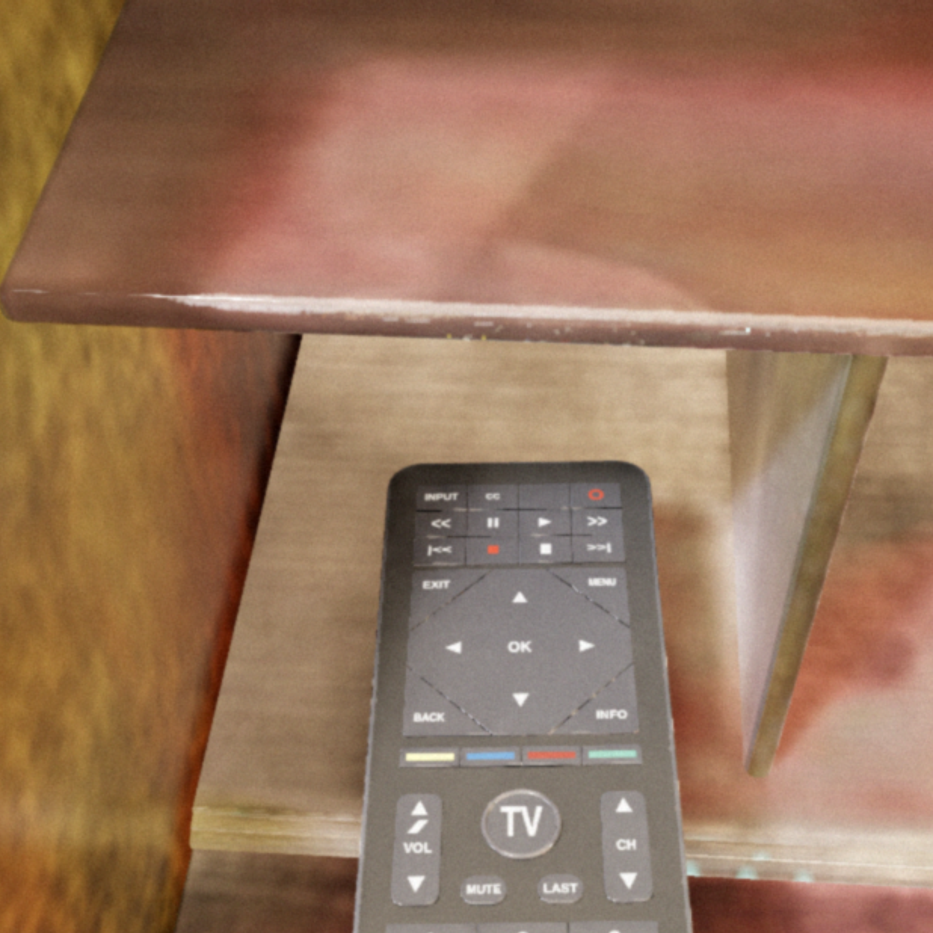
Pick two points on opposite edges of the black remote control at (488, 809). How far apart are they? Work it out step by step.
Physical size ≈ 5.2 cm
Edges: (362, 809), (680, 809)
Size in the image = 680 - 362 = 318 px
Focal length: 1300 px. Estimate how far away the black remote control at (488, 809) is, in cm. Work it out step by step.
Distance = focal length × physical size / size in the image = 1300 × 5.2 / 318 = 21.3 cm
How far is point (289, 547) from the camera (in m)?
0.32
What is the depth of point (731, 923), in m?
0.27
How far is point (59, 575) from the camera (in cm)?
20.8
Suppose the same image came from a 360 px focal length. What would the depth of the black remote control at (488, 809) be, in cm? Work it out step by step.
Distance = focal length × physical size / size in the image = 360 × 5.2 / 318 = 5.9 cm
